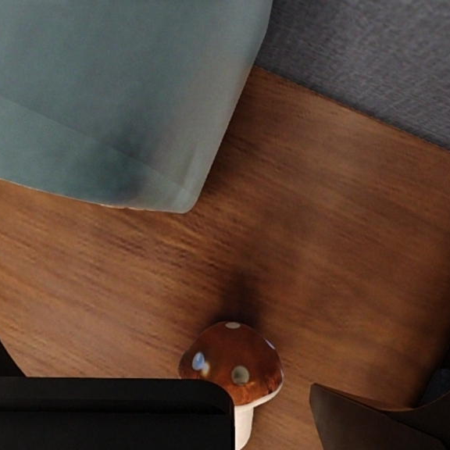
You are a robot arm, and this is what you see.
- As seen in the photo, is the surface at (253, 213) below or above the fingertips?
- above
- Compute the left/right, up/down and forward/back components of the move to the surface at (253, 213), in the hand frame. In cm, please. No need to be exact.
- right: 1 cm, up: 7 cm, forward: 7 cm
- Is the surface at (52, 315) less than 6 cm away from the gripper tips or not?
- nope
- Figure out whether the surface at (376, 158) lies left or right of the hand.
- right
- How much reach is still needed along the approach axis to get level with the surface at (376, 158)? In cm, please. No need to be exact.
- about 8 cm
